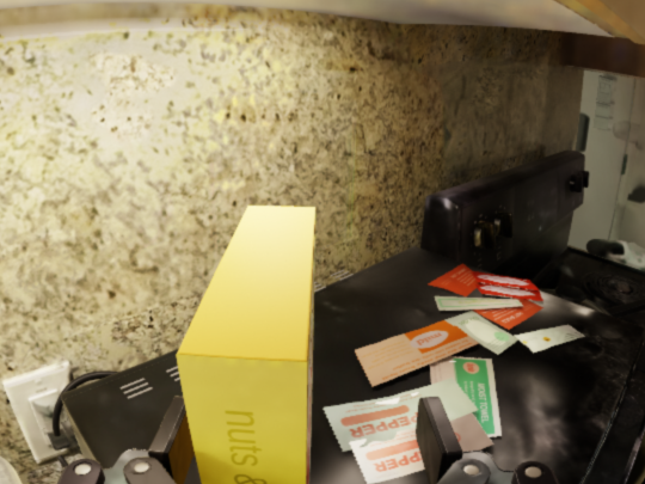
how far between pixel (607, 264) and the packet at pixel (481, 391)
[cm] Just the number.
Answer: 101.1
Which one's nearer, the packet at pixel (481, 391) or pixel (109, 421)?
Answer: pixel (109, 421)
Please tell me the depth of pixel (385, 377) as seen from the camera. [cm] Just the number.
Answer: 35.7
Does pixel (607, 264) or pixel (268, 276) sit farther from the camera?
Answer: pixel (607, 264)
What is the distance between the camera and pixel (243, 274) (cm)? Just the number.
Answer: 16.9
